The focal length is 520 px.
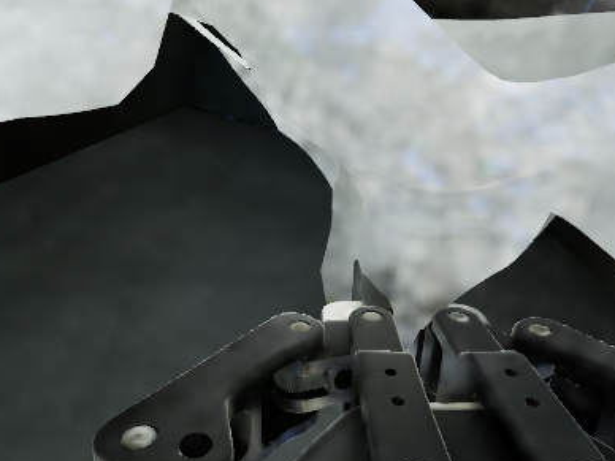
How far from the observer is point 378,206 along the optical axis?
0.13m

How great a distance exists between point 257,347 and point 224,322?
114 millimetres

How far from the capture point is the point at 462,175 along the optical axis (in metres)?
0.11

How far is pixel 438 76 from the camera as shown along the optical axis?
0.297 ft

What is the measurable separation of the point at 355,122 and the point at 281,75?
17 mm

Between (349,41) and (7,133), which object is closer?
(349,41)

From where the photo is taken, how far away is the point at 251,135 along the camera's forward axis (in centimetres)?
62.2

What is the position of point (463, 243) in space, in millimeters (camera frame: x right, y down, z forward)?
(39, 3, 130)

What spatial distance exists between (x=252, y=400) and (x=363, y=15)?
2.89 inches

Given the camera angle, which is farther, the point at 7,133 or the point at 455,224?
the point at 7,133

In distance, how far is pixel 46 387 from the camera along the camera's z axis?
0.523 ft

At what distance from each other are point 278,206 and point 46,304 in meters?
0.21

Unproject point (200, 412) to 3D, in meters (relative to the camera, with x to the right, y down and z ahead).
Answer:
(-0.019, 0.033, 0.090)

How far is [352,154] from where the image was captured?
0.372ft

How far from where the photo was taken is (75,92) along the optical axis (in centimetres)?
9.7

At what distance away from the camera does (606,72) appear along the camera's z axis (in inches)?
4.41

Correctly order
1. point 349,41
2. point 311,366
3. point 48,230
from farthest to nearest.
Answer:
point 48,230 → point 311,366 → point 349,41

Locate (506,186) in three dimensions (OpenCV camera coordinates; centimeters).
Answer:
(4.6, -1.0, 12.3)

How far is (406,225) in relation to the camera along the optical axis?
129mm

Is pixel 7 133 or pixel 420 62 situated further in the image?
pixel 7 133

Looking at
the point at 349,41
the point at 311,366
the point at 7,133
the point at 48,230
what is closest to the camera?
the point at 349,41

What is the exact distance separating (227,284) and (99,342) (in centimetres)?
8.0

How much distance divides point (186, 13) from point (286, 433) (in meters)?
0.10
